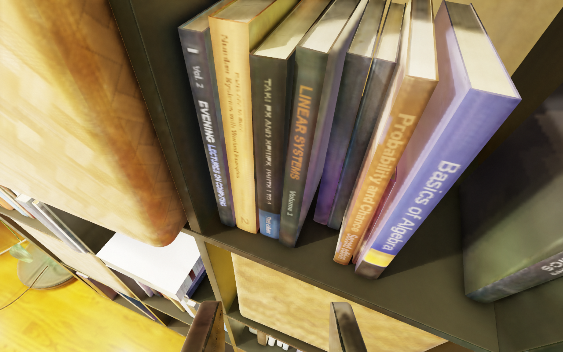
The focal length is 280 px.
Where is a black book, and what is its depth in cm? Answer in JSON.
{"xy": [382, 64], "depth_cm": 19.2}
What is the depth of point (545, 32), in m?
0.386
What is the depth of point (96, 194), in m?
0.265
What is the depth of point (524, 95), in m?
0.387
